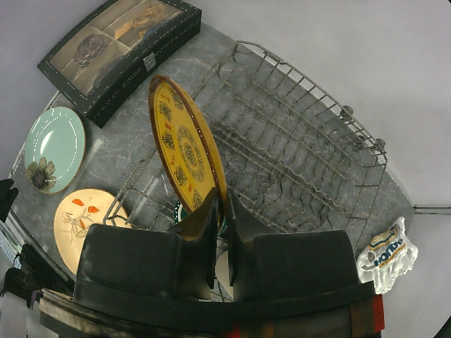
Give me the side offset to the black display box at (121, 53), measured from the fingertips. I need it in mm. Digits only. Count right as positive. -207
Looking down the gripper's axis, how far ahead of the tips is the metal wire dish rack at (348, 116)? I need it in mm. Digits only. 240
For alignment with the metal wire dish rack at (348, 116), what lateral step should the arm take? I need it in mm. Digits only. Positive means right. 265
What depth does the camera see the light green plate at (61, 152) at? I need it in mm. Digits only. 338
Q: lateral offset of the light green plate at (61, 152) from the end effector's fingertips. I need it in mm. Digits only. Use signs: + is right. -361
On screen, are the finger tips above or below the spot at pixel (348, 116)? below
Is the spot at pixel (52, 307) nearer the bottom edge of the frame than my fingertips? yes
